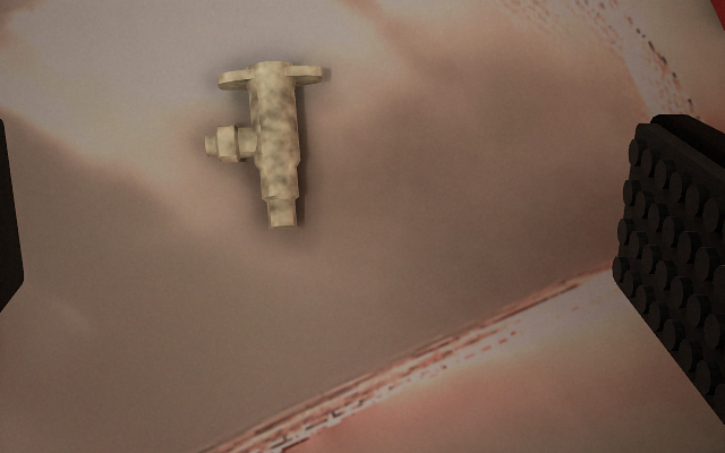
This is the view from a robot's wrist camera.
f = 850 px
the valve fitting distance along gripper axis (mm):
143
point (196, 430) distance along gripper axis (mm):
112
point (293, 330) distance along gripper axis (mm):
126
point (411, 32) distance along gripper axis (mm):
171
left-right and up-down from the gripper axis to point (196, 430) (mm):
39 left, 116 down
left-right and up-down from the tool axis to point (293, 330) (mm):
10 left, 90 down
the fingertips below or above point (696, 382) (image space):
above
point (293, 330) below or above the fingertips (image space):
below
